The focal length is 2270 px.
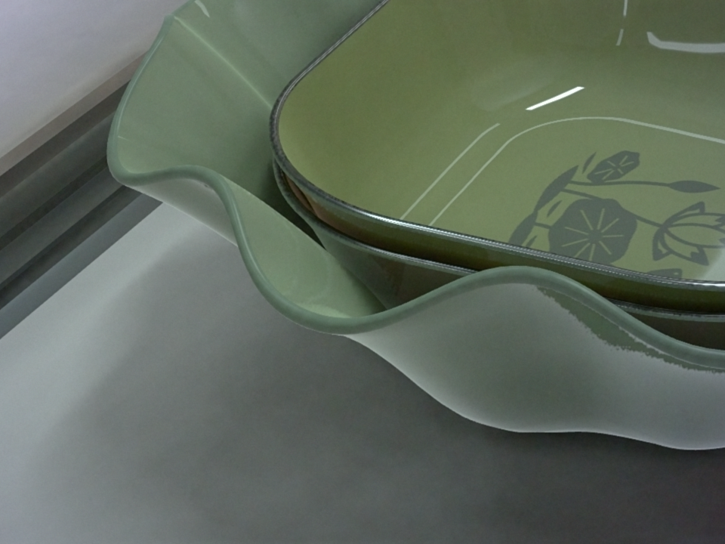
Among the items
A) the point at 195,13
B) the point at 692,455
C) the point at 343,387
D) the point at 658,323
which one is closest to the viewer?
the point at 658,323

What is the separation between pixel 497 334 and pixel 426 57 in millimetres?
135

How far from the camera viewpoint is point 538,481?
0.450 meters

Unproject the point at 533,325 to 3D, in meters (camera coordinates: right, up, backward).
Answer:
(0.031, -0.010, -0.407)

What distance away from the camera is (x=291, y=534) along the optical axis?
0.442 m

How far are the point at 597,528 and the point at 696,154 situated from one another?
0.119 m

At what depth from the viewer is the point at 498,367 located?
0.421m

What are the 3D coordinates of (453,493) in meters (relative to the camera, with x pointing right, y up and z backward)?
(0.018, -0.044, -0.449)

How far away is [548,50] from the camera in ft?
1.794

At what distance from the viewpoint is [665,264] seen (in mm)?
481

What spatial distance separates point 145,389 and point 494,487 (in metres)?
0.087

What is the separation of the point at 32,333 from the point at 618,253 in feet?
0.444

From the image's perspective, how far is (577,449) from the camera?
458 millimetres

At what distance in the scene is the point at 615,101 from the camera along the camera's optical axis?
1.775 feet

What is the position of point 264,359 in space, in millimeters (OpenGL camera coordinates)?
(-22, -19, -499)

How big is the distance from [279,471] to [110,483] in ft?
0.113

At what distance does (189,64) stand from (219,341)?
0.065 meters

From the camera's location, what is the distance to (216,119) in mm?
482

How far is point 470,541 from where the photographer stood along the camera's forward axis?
435mm

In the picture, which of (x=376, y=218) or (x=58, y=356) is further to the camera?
(x=58, y=356)

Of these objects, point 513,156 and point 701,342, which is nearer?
point 701,342

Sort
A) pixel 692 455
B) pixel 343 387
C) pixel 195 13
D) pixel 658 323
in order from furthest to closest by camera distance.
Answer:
pixel 195 13, pixel 343 387, pixel 692 455, pixel 658 323

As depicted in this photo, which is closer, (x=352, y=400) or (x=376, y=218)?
(x=376, y=218)
